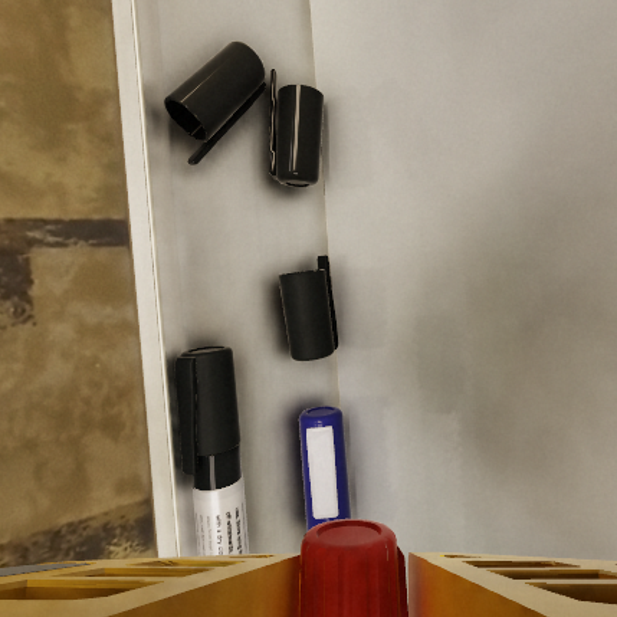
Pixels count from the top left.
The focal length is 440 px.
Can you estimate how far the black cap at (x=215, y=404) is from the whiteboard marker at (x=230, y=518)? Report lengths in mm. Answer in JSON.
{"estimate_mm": 35}
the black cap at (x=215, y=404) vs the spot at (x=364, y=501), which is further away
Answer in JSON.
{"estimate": "spot at (x=364, y=501)"}
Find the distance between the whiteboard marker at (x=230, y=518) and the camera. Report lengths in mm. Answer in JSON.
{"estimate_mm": 141}
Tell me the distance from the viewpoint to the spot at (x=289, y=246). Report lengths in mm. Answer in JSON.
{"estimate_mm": 162}
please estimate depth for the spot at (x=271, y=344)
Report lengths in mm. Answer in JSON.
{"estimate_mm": 161}
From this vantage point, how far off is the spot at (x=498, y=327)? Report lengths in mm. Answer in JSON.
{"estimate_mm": 95}
